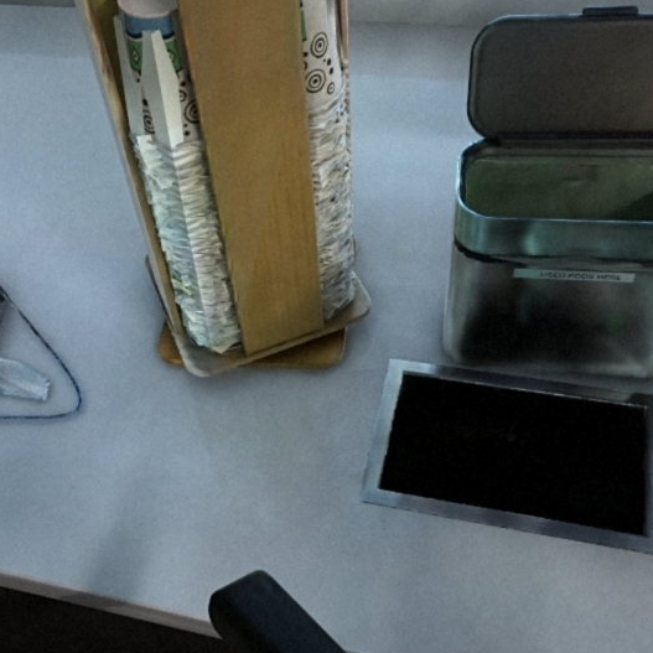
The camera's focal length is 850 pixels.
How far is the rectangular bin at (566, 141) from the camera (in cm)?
82.7
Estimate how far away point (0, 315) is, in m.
1.049
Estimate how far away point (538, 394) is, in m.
0.910
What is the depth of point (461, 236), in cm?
80.3
